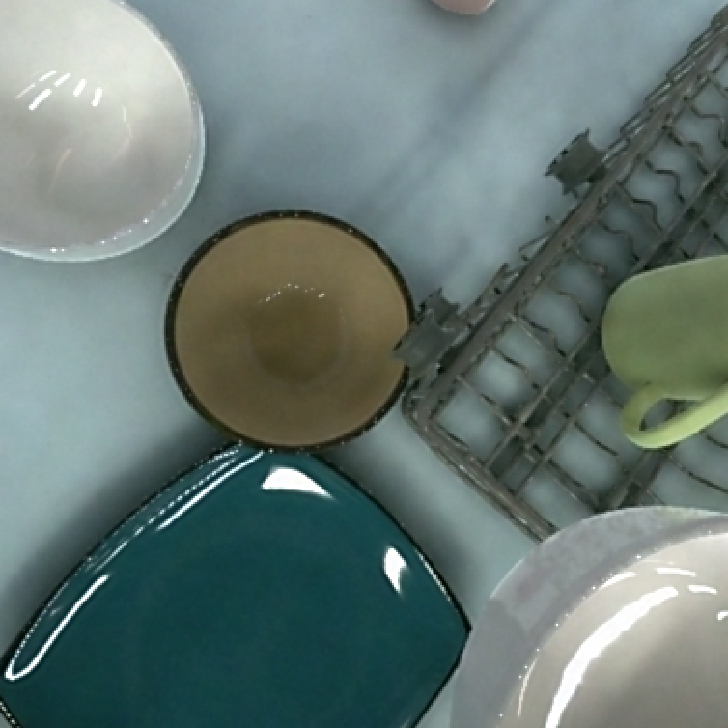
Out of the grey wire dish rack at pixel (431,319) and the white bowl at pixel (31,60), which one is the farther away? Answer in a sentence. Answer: The white bowl lies farther out.
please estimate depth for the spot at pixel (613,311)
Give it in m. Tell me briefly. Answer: About 0.285 m.
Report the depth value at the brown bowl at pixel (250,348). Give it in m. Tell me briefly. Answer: Depth: 0.273 m.
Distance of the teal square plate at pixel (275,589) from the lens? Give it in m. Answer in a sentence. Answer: The depth is 0.273 m.
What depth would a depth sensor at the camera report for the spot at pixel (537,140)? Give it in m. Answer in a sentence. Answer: Its depth is about 0.311 m.
